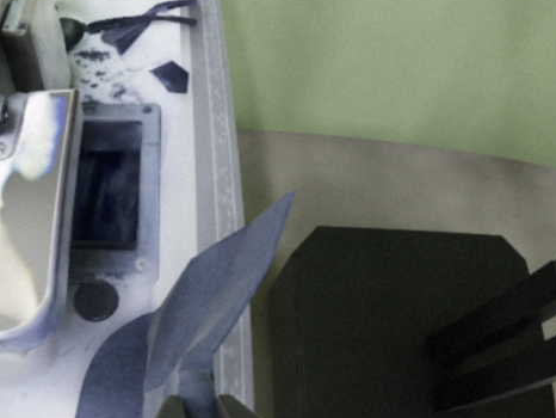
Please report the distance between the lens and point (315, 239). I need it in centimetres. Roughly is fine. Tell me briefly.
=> Seen from the camera, point (315, 239) lies at a depth of 91 centimetres.
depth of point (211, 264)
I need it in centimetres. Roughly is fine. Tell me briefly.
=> The depth of point (211, 264) is 20 centimetres.
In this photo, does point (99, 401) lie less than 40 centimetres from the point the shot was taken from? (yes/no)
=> Yes.
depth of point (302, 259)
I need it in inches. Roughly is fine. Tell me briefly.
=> From the viewpoint of this photo, point (302, 259) is 34 inches away.
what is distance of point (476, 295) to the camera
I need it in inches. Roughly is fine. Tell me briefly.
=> From the lens, point (476, 295) is about 37 inches away.
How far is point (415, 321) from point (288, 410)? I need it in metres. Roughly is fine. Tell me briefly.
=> The estimated distance from point (288, 410) to point (415, 321) is 0.30 metres.
